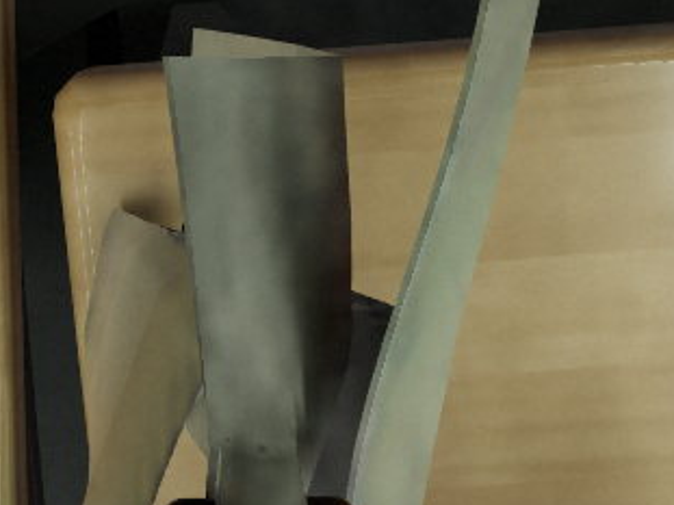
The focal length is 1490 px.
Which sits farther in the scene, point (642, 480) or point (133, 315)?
point (642, 480)

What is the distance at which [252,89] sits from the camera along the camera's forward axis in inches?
6.53

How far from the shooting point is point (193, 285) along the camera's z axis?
153 millimetres

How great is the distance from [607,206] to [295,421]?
0.196m

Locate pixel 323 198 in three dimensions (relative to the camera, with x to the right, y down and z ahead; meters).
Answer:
(-0.002, -0.007, 0.183)

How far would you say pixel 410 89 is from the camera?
32.8 cm

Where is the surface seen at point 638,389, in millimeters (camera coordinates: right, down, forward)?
(68, 31, 346)

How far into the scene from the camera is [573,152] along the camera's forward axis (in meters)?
0.334

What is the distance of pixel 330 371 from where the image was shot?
0.188 meters

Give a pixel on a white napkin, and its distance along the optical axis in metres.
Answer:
[196, 352], 0.193 metres

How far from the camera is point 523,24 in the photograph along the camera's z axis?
171 mm

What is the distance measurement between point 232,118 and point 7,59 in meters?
0.192

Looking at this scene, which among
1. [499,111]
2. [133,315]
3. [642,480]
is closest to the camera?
[499,111]

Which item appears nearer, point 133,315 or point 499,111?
point 499,111

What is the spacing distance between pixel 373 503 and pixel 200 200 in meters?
0.039

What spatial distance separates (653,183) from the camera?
33.8 centimetres

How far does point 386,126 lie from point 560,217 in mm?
44

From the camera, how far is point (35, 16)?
47.8 cm
